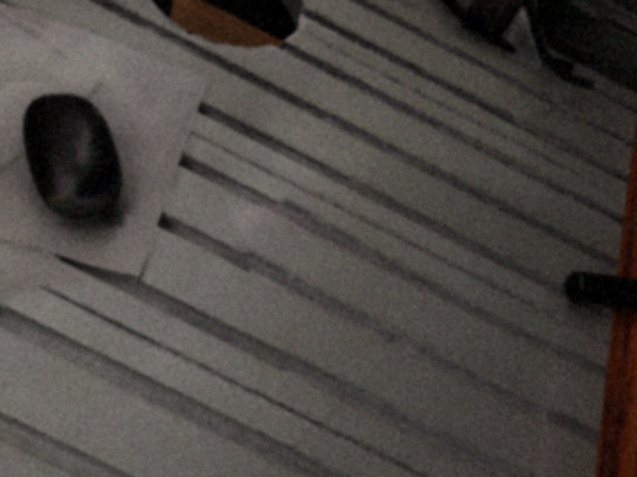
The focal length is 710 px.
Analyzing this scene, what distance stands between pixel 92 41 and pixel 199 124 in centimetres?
7.6

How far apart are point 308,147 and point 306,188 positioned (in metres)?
0.03

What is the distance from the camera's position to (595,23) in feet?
1.74

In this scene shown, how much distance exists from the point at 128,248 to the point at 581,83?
35.6cm

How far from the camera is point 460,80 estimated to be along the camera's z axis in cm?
48.5

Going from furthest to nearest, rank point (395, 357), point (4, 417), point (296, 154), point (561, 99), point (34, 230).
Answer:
1. point (561, 99)
2. point (296, 154)
3. point (395, 357)
4. point (34, 230)
5. point (4, 417)

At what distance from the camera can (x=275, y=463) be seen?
0.30 metres

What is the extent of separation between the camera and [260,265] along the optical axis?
355 millimetres

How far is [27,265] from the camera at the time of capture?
1.028ft

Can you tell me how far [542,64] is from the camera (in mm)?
525

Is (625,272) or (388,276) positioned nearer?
(388,276)

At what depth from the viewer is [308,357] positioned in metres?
0.33

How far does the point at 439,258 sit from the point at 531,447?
0.11 m

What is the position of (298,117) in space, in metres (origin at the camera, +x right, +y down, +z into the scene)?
(-0.012, -0.070, 0.418)

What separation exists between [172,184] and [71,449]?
0.462ft

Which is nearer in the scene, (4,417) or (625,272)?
(4,417)

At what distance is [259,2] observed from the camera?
544 mm

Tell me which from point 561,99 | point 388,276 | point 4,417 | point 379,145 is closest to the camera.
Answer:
point 4,417

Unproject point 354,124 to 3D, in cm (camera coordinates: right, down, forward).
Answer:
(2.2, -6.8, 42.9)

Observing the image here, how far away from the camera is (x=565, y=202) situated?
44.6cm

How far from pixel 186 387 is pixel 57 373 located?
0.05 m

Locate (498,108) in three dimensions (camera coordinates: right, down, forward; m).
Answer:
(0.120, -0.087, 0.481)
